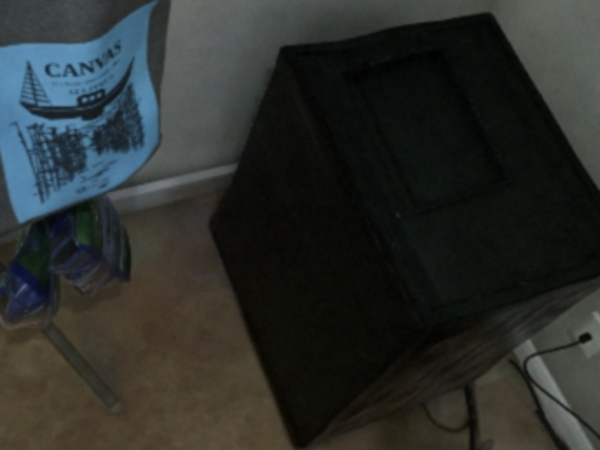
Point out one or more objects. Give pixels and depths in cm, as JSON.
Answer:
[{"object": "grey tote bag", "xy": [61, 46], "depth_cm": 71.2}, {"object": "black cabinet", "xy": [461, 234], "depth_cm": 131.4}]

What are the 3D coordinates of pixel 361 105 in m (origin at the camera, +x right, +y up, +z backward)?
(0.114, 0.219, -1.414)

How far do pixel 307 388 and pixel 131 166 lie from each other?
0.882 meters

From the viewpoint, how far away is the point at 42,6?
68.2 cm

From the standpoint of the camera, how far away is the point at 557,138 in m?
1.471

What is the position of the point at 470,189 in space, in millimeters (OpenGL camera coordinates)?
(303, 64, -1382)

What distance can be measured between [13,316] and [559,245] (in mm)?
888

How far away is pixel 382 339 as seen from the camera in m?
1.317

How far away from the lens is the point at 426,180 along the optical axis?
1.373 m

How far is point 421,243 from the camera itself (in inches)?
50.51

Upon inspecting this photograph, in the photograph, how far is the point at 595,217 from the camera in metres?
1.405

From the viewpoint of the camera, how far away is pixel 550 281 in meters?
1.305

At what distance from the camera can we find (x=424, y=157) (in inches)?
54.95

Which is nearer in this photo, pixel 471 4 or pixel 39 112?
pixel 39 112

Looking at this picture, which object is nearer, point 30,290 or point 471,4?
point 30,290

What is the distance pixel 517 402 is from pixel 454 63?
0.918 metres

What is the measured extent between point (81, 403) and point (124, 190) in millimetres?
492
